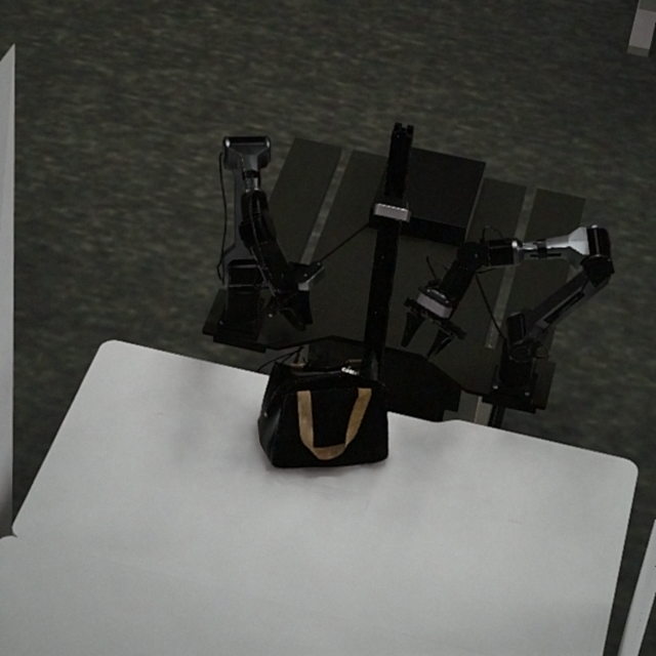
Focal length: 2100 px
the depth at the black bag at [306, 413]? Answer in a sentence. Measured from the camera, the black bag at [306, 413] is 4.25 metres away.
Determine the distance from the black bag at [306, 413] to point [334, 218]. Answer in a sentence. The direct distance between the black bag at [306, 413] and point [334, 218] works out to 0.81 metres.
whats closer to the camera point [334, 218] or point [282, 504]
Answer in a sentence. Point [334, 218] and point [282, 504] differ in depth, and the closer of them is point [282, 504].
Tell me how far into the scene point [297, 597] sits, measured from the camera. Answer in a sentence. The camera depth at point [297, 597] is 4.08 metres.
